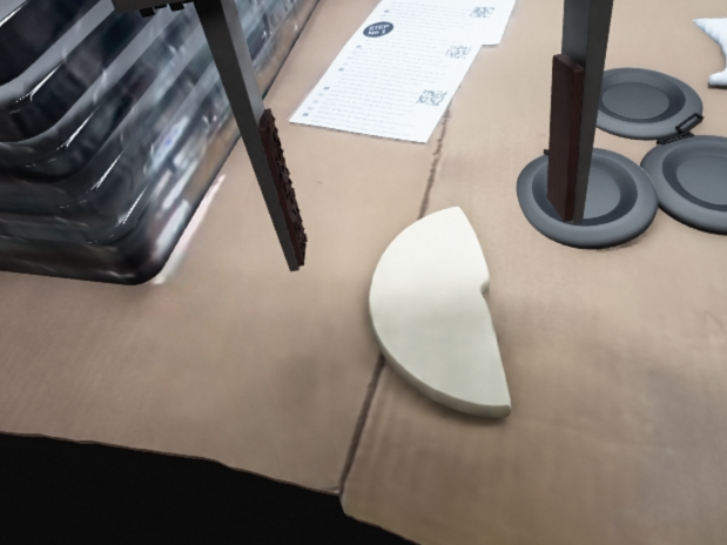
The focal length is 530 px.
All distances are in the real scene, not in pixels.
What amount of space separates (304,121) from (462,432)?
0.713 feet

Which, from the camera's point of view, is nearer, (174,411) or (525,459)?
(525,459)

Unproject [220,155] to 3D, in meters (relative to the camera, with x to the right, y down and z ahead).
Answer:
(-0.086, -0.070, 0.314)

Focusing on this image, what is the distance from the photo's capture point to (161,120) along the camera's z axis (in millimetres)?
258

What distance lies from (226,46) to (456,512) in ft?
0.541

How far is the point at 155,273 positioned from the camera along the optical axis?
0.268m

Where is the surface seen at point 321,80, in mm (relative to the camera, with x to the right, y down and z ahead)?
(-29, -131, 358)

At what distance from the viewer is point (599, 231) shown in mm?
238

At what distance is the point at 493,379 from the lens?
197 millimetres

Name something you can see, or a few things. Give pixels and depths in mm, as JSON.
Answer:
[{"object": "printed paper sheets", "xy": [409, 54], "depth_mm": 359}, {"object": "cream half disc", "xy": [436, 298], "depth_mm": 223}]

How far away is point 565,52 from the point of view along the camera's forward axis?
170 mm

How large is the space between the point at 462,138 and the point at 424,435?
0.172 m

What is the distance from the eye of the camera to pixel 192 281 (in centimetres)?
26.3

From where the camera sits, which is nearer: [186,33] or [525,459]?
[525,459]

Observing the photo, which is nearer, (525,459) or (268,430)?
(525,459)

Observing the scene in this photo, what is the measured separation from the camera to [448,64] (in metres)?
0.344

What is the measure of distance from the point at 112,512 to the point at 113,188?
918 millimetres

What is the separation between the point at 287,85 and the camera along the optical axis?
368 mm
